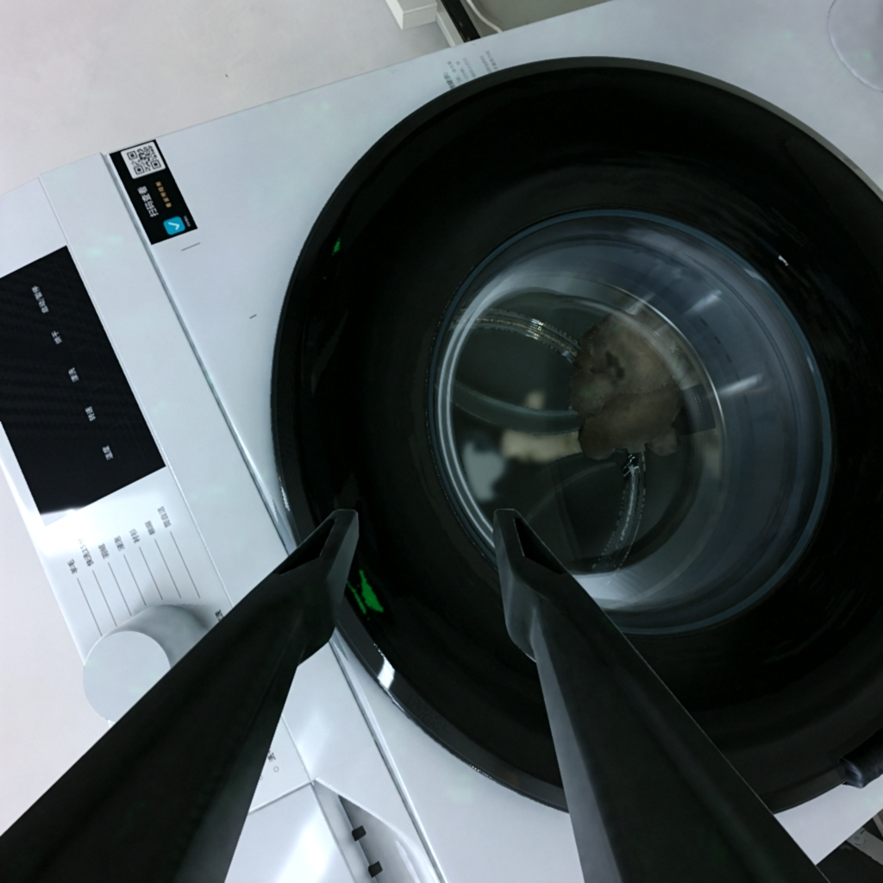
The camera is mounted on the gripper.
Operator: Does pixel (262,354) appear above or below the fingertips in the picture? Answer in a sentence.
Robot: Pixel (262,354) appears above the fingertips in the picture.
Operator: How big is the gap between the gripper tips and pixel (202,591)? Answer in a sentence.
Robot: The fingertips are 8.4 in from pixel (202,591).
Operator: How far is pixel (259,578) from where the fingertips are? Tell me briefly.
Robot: 7.6 in away.
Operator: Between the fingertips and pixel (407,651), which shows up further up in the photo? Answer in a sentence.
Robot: In the photo, the fingertips appear further up.
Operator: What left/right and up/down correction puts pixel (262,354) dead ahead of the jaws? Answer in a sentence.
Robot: Shift 4.2 in to the left and 0.1 in up.
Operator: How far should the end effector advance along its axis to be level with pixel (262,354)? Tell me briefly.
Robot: Pixel (262,354): 7.4 in.
